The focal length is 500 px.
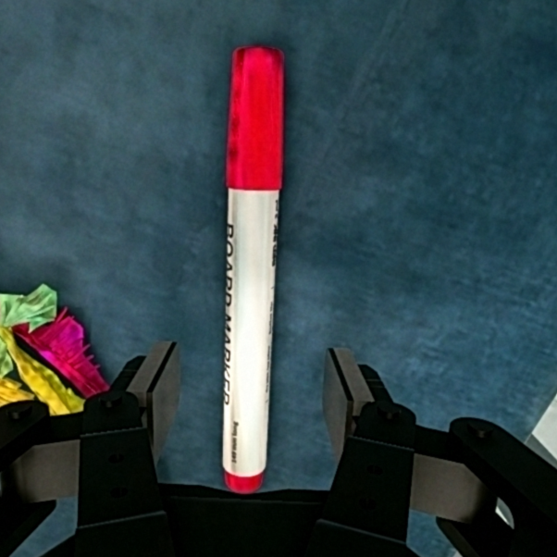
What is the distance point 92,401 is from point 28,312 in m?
0.058

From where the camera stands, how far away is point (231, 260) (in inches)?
6.12

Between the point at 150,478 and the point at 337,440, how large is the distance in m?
0.066

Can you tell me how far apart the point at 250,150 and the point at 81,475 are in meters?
0.098

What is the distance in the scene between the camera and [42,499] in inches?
4.14

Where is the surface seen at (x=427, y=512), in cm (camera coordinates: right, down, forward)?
(3.2, 5.1, 11.0)

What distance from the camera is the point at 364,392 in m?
0.125

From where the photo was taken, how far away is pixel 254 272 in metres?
0.154

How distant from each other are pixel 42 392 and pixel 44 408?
0.178ft

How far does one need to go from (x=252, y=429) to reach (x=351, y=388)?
0.054 meters

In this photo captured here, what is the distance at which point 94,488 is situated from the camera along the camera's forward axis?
0.246 feet

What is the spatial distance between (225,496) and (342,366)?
62mm

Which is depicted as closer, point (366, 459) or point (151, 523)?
point (151, 523)

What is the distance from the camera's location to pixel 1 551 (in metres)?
0.094

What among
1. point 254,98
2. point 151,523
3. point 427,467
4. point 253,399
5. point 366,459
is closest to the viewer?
point 151,523

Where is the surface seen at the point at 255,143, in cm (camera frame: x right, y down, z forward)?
(-0.7, -3.9, 14.4)

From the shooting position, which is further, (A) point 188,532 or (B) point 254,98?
(B) point 254,98

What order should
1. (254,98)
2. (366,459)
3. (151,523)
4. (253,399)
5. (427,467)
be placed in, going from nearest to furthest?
(151,523) → (366,459) → (427,467) → (254,98) → (253,399)

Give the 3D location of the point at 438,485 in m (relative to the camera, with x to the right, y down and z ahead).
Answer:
(0.034, 0.044, 0.108)

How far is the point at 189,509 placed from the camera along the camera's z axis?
0.081m

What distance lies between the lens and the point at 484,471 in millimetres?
98

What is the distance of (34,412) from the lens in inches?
4.14

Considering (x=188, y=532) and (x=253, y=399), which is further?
(x=253, y=399)
